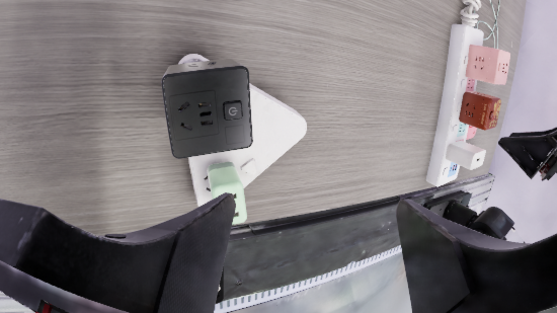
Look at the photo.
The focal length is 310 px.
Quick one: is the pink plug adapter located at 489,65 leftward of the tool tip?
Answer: No.
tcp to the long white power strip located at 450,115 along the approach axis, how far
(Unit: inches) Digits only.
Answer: 12.3
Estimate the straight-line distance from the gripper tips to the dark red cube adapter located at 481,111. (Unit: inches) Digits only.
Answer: 17.2
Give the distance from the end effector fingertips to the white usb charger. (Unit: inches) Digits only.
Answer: 17.1
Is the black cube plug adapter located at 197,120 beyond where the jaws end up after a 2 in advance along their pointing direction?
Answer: Yes.
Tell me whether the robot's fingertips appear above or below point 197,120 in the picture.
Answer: Below.
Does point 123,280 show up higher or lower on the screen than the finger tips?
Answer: Lower.
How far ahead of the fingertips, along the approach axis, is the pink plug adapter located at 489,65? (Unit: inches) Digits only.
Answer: 13.0
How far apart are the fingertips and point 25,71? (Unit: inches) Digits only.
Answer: 10.3
